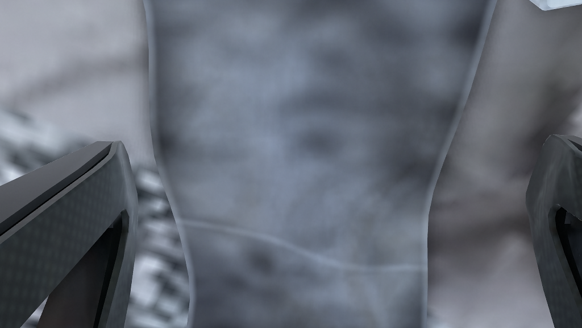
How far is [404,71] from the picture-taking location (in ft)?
0.262

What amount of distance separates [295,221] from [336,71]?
33 mm

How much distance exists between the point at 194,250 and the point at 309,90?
0.140ft

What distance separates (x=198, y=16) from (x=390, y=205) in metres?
0.049

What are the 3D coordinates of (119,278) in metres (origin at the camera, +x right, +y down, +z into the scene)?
(-0.025, 0.017, 0.075)

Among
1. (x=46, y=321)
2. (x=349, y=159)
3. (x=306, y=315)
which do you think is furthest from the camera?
(x=306, y=315)

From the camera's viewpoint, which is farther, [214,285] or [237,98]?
[214,285]

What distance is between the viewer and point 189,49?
82 mm

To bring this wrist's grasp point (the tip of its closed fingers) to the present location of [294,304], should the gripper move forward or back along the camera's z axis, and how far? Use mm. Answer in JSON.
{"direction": "forward", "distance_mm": 26}

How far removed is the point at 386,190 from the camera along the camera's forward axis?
9.5 cm

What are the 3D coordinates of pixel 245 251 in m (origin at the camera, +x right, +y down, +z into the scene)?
(-0.009, 0.018, 0.106)

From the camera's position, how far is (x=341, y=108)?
86 mm

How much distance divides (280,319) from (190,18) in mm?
67

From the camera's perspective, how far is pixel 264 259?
0.351ft

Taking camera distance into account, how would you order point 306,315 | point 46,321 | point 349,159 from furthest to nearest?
point 306,315 → point 349,159 → point 46,321

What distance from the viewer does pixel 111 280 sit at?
0.073 meters

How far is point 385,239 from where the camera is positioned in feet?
0.336

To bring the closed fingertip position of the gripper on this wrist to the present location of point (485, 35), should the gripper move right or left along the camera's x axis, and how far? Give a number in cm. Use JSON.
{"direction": "right", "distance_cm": 2.1}

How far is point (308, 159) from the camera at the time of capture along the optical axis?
0.309ft

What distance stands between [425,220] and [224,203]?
4.0 centimetres

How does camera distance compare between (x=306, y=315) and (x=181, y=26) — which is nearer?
(x=181, y=26)

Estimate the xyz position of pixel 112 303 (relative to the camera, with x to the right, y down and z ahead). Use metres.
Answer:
(-0.025, 0.020, 0.072)

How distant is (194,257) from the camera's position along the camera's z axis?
0.106 metres

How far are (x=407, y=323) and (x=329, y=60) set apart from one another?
6.4 centimetres

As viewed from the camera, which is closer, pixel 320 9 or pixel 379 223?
pixel 320 9

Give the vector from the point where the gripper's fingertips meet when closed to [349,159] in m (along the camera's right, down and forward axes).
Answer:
(0.003, -0.004, 0.007)

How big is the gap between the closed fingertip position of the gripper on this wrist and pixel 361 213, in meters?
0.016
